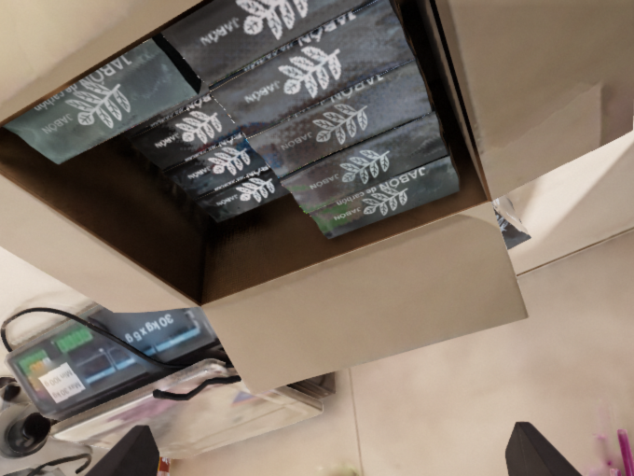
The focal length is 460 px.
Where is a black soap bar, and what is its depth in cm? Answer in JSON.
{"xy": [183, 137], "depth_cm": 33.5}
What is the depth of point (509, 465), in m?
0.115
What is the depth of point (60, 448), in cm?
83.1
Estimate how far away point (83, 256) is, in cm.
32.3
